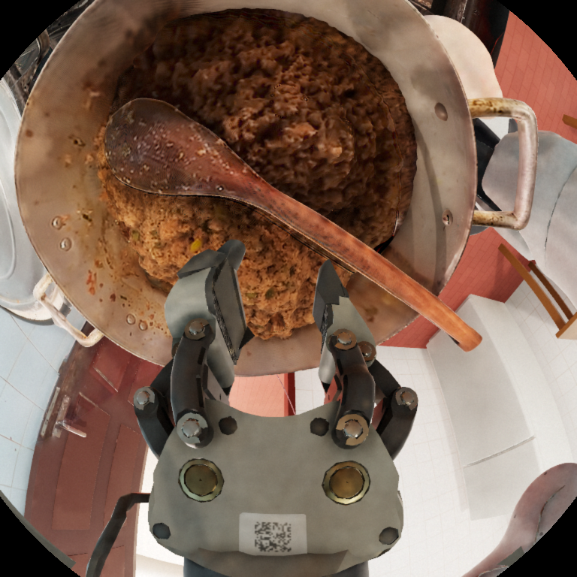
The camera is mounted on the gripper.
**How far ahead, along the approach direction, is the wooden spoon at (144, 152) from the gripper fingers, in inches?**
Still 2.4 in.

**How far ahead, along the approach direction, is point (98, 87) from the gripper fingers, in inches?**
Still 3.4 in.

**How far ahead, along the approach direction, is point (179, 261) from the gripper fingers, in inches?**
Still 2.1 in.

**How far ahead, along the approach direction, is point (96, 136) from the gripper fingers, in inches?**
Still 4.4 in.

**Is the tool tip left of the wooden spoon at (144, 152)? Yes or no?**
No.

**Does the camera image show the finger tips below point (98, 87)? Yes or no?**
Yes.

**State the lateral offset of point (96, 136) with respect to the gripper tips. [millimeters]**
Around 176 mm left.

